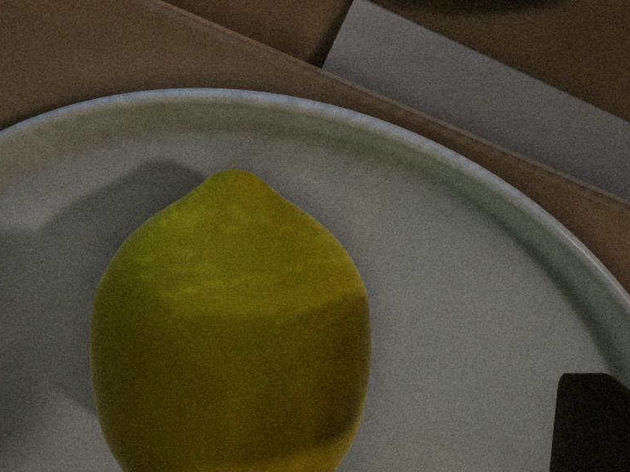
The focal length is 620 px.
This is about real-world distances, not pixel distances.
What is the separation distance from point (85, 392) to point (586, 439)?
14.6 centimetres

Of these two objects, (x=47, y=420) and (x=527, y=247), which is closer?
(x=527, y=247)

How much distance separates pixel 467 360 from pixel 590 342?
0.101 ft

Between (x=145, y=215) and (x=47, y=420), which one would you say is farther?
(x=47, y=420)

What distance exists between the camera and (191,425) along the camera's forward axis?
0.362 ft

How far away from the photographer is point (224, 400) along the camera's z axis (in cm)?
10.9

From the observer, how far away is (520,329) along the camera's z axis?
0.537ft

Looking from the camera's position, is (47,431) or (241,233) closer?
(241,233)

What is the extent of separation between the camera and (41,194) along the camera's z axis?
0.166 meters

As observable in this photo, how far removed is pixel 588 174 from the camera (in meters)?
0.187

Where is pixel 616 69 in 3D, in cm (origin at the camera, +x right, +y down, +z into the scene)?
(8.8, -4.9, 18.5)

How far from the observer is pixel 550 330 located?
6.42 inches

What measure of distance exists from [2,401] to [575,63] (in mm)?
202

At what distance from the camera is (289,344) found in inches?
4.38

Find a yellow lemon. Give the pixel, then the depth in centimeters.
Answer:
[211,312], 10.9 centimeters

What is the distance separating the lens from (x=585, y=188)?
161 millimetres

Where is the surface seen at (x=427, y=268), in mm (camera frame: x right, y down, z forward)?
(29, 8, 161)

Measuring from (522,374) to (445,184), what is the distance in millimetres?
57
